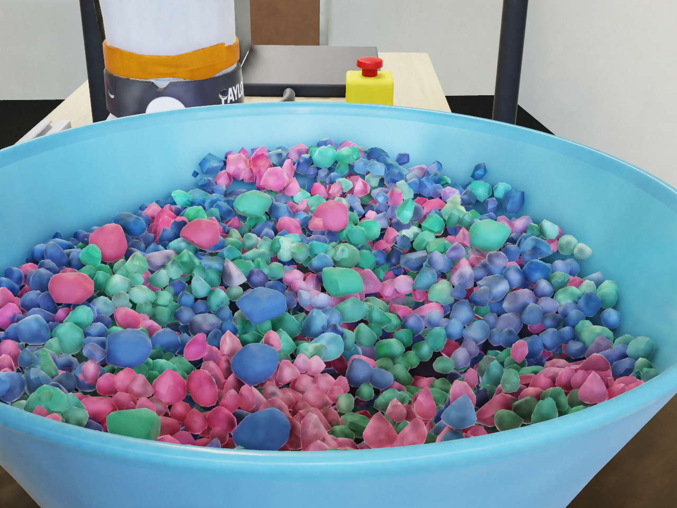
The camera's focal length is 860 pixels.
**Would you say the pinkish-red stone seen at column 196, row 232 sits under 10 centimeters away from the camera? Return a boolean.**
false

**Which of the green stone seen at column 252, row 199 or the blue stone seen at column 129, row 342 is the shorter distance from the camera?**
the blue stone

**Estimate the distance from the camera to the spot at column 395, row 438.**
16.1 centimeters

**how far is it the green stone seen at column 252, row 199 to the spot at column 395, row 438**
9.6 centimeters

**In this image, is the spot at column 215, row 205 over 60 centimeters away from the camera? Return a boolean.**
false

